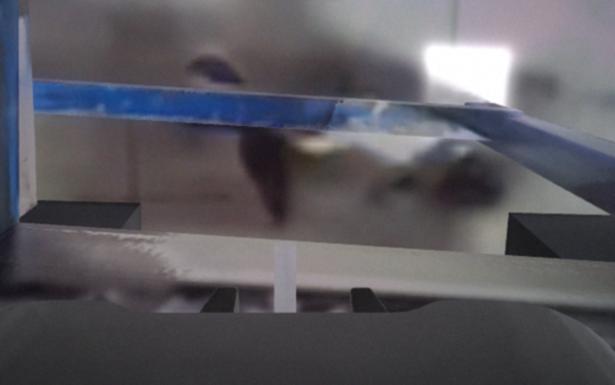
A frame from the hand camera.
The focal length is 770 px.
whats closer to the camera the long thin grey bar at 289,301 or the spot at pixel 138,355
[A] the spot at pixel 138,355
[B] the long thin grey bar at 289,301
[A] the spot at pixel 138,355
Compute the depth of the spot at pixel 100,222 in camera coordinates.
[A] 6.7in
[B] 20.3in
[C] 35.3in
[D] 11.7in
[C] 35.3in
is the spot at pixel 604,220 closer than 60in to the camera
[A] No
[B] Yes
[B] Yes
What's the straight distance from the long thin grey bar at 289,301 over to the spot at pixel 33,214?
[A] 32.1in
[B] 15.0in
[A] 32.1in
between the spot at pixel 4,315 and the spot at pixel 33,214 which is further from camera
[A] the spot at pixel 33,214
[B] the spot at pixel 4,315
[A] the spot at pixel 33,214
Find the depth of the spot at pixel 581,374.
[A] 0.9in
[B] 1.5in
[B] 1.5in
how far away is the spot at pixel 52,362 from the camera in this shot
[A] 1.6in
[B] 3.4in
[A] 1.6in
